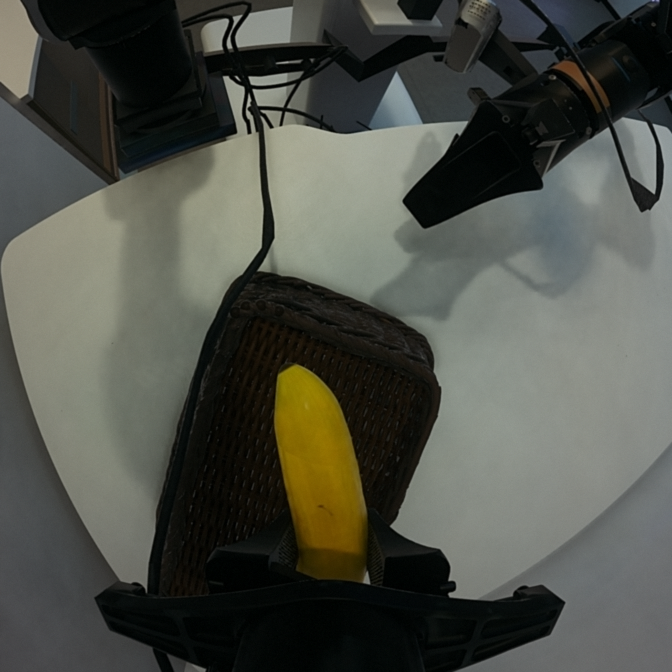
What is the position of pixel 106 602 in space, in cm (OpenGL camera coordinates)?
(-8.1, -9.4, -7.5)

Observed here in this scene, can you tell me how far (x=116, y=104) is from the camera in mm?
201

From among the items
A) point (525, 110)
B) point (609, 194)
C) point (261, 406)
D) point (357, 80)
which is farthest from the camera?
point (357, 80)

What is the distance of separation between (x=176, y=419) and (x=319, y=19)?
0.540m

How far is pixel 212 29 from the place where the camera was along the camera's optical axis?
0.642 m

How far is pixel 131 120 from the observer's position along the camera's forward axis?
0.684ft

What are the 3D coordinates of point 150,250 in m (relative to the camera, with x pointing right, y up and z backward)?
(-0.163, 0.075, -0.266)

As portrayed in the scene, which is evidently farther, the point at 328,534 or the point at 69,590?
the point at 69,590

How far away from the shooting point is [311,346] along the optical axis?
0.196 m

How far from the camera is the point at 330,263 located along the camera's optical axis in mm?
292

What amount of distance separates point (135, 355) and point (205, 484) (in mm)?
143

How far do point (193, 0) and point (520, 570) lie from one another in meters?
2.097

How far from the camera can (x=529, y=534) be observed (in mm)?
342

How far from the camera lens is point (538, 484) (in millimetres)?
340

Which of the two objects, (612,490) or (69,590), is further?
(612,490)

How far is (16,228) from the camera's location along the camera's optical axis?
31.5cm

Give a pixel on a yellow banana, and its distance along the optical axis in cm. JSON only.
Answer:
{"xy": [316, 413], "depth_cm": 13.4}

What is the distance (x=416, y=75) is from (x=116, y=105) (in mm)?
1324
